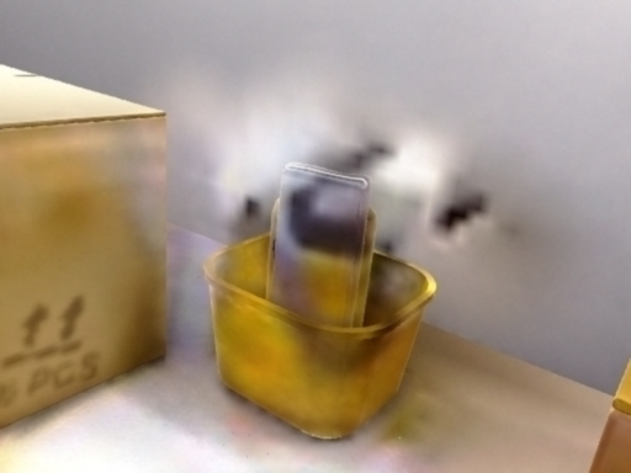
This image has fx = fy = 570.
Prompt: Measure how far point <206, 145> and the grey pack located at <328, 254> are from each other.
1) 210 mm 2) 413 mm
Response: 2

Prompt: I'd like the distance from the camera to point <353, 228>.
1) 419 mm 2) 200 mm 3) 95 mm
Response: 1

Prompt: distance from camera to the grey pack located at <328, 254>?
1) 205 mm 2) 299 mm 3) 435 mm 4) 140 mm
Response: 3

Prompt: Please identify which of the yellow container located at <302, 363> and point <582, 297> is nearest the camera.
1) point <582, 297> 2) the yellow container located at <302, 363>
Response: 2

Prompt: For this image, determine the depth of point <206, 210>.
1) 821 mm 2) 485 mm 3) 170 mm 4) 287 mm
Response: 1

Prompt: For my depth test, please say which of point <206, 145> and point <281, 70> is the farther object.
1) point <281, 70> 2) point <206, 145>
Response: 2

Prompt: What's the length of the vector from point <281, 70> to the yellow container located at <302, 363>?
1) 395 mm 2) 677 mm 3) 1160 mm 4) 1986 mm
Response: 1

